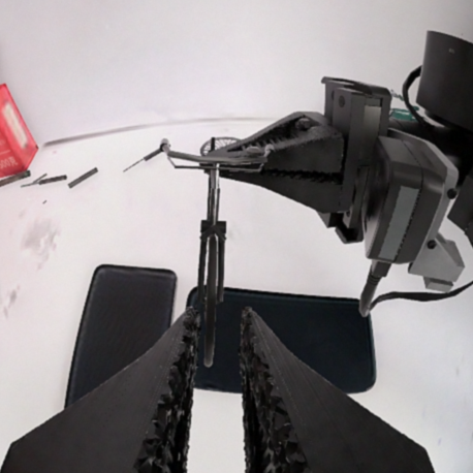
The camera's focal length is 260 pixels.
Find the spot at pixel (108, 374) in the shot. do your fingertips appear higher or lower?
In the shot, the fingertips appear higher than the spot at pixel (108, 374).
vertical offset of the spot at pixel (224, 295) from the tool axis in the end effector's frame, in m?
It's 0.057 meters down in the gripper's frame.
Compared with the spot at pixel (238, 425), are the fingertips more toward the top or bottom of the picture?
The fingertips are nearer the top of the picture than the spot at pixel (238, 425).
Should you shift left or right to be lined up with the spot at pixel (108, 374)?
Going by the photo, left.
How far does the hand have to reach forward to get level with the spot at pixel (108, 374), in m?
0.028 meters in the pointing direction.
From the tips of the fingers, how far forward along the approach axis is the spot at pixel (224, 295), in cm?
Around 8.7 centimeters forward.
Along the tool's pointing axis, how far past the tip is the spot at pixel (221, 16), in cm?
About 26.0 centimeters, forward only.
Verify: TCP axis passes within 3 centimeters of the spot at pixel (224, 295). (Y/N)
N
